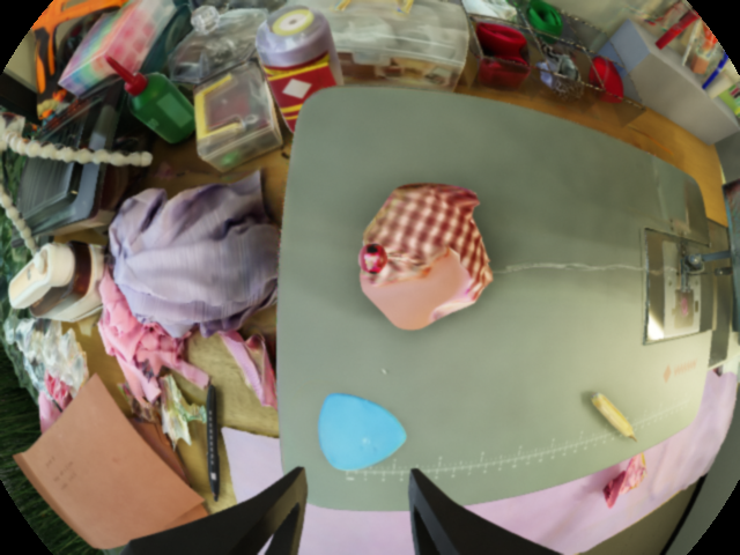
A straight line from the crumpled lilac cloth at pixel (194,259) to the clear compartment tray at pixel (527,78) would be 33.5 centimeters long.
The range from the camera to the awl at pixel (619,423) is 12.7 centimeters.
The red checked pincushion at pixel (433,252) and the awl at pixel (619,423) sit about 18.2 centimeters from each other.
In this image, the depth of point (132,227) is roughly 18.0 centimeters.
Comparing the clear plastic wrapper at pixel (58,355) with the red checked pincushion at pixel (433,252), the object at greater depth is the clear plastic wrapper.
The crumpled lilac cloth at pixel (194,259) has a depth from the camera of 18.2 centimeters.
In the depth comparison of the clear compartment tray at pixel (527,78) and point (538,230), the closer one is point (538,230).
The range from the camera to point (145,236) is 17.7 centimeters.
